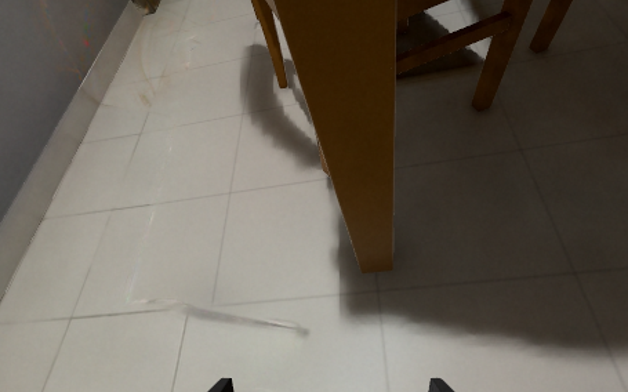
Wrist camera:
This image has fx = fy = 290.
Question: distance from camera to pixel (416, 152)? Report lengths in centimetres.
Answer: ~71.7 centimetres.

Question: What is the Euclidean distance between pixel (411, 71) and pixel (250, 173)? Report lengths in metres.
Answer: ~0.565 metres.

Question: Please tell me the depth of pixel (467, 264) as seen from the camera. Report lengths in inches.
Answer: ~21.5 inches.

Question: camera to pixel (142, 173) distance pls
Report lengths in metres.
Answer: ~0.916 metres.

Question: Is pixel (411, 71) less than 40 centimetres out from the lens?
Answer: Nope.

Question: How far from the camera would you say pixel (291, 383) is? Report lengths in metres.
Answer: ~0.513 metres.

